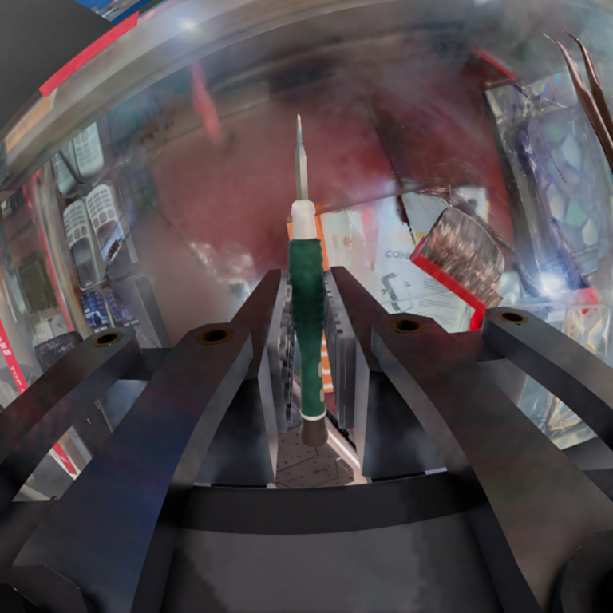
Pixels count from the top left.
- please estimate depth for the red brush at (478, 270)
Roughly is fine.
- 0.11 m.
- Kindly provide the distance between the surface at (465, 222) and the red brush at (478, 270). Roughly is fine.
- 0.02 m.
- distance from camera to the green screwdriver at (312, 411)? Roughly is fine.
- 0.11 m.
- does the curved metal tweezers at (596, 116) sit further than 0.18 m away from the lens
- No.
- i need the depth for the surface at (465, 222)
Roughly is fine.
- 0.11 m.
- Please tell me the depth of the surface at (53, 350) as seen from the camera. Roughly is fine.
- 0.18 m.
